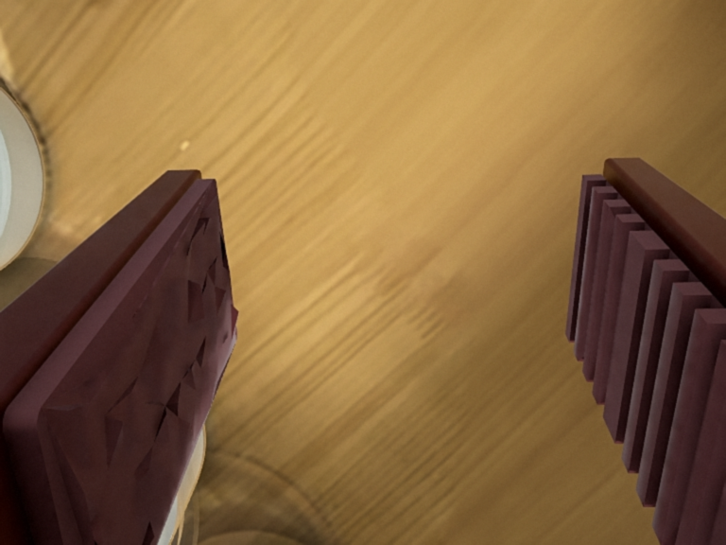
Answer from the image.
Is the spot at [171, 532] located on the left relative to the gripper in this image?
yes
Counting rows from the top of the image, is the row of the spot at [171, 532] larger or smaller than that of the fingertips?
larger
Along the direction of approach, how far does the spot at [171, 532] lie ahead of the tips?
7.2 cm
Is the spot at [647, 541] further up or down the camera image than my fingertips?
down
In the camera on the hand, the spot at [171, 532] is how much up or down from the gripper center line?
down 12.3 cm
